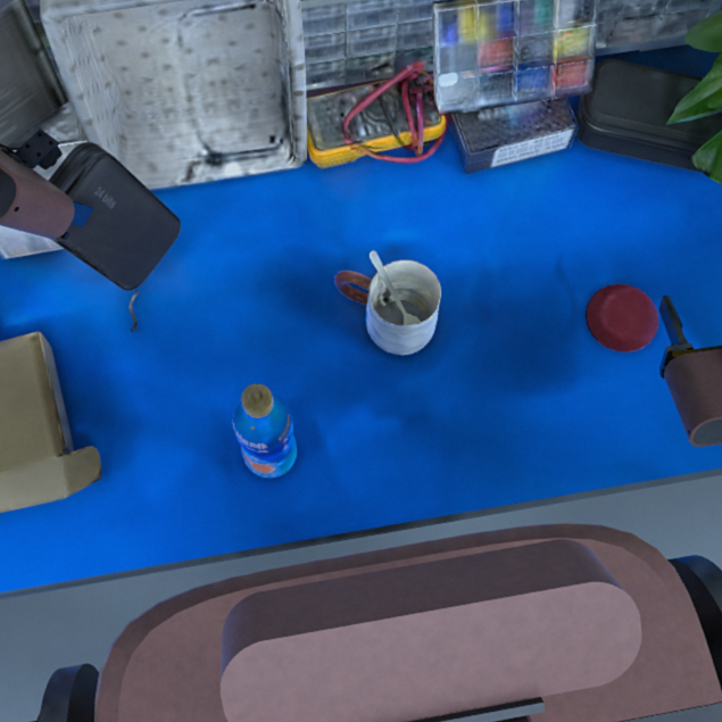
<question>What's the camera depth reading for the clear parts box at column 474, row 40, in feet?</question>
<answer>4.0 feet.</answer>
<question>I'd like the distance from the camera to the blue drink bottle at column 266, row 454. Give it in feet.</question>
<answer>3.6 feet from the camera.</answer>
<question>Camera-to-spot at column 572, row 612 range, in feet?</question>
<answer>Depth: 1.2 feet.</answer>
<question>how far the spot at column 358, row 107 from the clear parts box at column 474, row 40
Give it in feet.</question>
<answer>I'd say 0.5 feet.</answer>
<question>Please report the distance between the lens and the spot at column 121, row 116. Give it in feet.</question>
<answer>4.2 feet, roughly.</answer>
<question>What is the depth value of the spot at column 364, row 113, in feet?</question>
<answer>Maybe 4.3 feet.</answer>
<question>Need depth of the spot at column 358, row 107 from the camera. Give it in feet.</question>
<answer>Looks like 4.2 feet.</answer>
